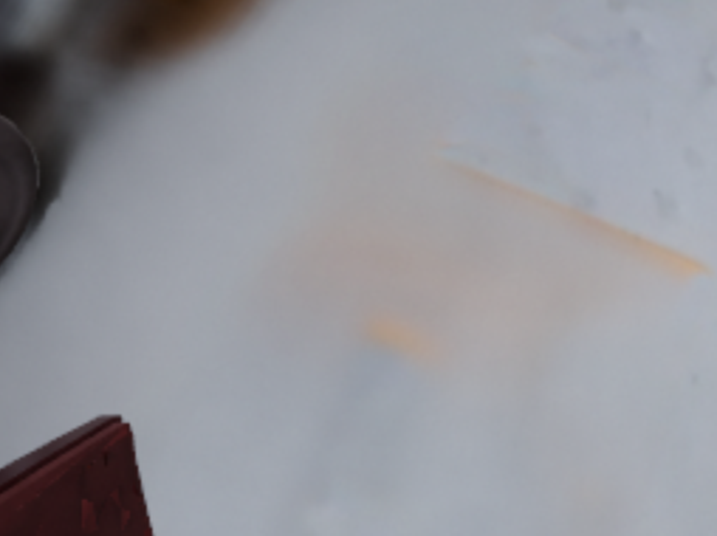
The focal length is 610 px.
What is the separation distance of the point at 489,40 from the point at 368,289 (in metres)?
0.286

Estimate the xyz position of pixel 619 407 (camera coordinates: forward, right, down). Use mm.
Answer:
(465, 219, 115)

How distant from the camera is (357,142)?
1.849 feet

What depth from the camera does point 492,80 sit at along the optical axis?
0.569m

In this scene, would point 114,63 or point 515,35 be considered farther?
point 114,63

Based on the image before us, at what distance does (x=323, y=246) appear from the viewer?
1.763ft

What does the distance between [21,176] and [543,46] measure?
20.66 inches

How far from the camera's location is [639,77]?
0.555 meters

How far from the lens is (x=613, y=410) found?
465 millimetres

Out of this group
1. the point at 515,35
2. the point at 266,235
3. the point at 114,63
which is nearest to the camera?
the point at 266,235

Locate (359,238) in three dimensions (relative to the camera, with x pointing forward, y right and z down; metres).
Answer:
(0.535, 0.001, -0.026)

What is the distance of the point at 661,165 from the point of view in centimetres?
52.5

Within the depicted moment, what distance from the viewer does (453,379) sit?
0.490 meters

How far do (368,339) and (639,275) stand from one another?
0.246 meters

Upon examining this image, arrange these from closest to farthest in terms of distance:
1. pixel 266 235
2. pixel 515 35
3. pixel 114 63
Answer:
pixel 266 235, pixel 515 35, pixel 114 63

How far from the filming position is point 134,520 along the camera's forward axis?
0.251 feet

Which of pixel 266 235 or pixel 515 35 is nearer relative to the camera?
pixel 266 235

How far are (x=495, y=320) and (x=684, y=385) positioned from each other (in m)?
0.178

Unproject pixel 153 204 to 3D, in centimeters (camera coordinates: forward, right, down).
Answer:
(57.3, -20.0, -6.6)

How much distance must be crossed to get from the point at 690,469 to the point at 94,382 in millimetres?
546

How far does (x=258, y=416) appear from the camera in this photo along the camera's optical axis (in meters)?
0.501

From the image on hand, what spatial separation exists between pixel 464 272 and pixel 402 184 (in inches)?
3.90
